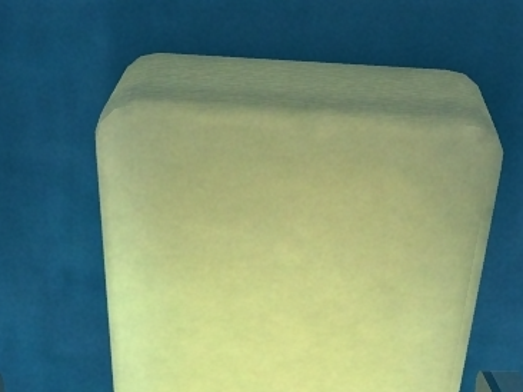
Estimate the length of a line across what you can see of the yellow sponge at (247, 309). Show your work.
Physical span ≈ 6.9 cm
Edge pixels: (107, 301), (471, 322)
Span in pixels = √((471 - 107)² + (322 - 301)²) = 365 px
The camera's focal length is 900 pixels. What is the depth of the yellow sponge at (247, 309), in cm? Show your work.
Distance = focal length × physical span / span in pixels = 900 × 6.9 / 365 = 17.0 cm
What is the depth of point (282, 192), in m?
0.156
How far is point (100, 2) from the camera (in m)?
0.168
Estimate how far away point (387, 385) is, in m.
0.179
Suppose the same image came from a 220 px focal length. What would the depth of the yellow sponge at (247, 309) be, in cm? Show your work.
Distance = focal length × physical span / span in pixels = 220 × 6.9 / 365 = 4.2 cm
